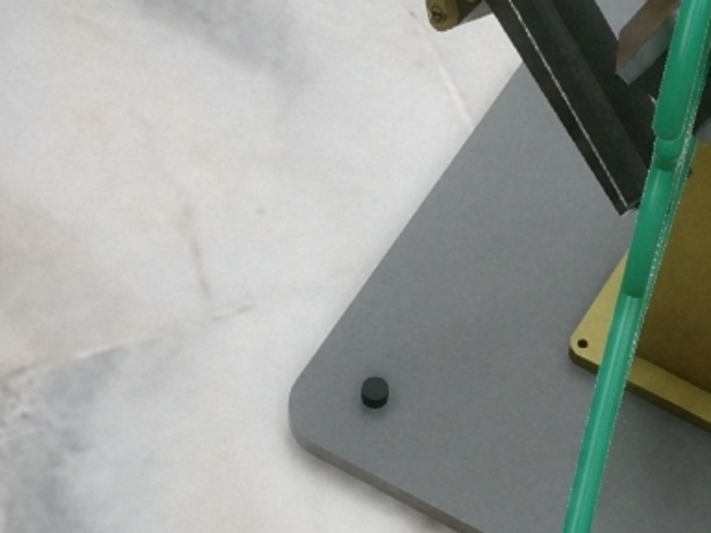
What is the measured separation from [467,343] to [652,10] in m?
0.987

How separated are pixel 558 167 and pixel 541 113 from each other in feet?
0.135

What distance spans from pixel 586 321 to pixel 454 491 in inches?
5.28

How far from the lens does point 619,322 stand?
1.956 ft

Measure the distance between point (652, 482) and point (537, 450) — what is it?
6.8 cm

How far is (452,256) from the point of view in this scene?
166.4 centimetres

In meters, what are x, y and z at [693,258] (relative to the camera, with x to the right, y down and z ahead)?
(0.184, -0.005, 1.510)

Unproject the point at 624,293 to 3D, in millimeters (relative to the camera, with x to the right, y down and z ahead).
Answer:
(58, 6, 600)

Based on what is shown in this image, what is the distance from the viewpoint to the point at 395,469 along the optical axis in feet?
5.196

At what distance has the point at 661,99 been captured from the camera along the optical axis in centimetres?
54.2

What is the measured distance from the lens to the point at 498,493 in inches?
62.10

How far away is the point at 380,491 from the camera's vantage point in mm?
1593

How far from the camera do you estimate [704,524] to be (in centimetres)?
157.0

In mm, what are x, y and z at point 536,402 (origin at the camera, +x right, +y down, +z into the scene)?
(104, 79, 1611)

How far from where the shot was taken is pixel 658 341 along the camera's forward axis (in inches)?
62.67

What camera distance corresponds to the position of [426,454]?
1590 mm
